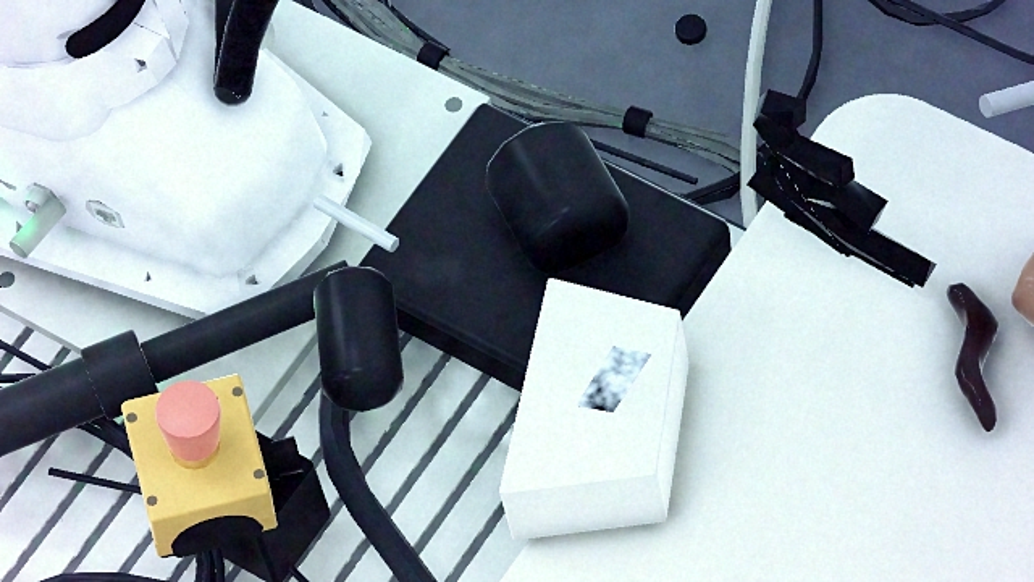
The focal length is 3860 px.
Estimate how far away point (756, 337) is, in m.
1.946
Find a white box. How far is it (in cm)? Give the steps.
Pixel: (609, 447)
Opposite edges: (576, 531), (630, 297)
Span in the image = sqrt((630 - 576)^2 + (531 - 297)^2) = 240 px
Physical span: about 11.8 cm
Distance = focal length * physical span / span in the image = 3860 * 11.8 / 240 = 189.8 cm
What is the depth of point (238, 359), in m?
2.024
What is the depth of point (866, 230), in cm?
191.6
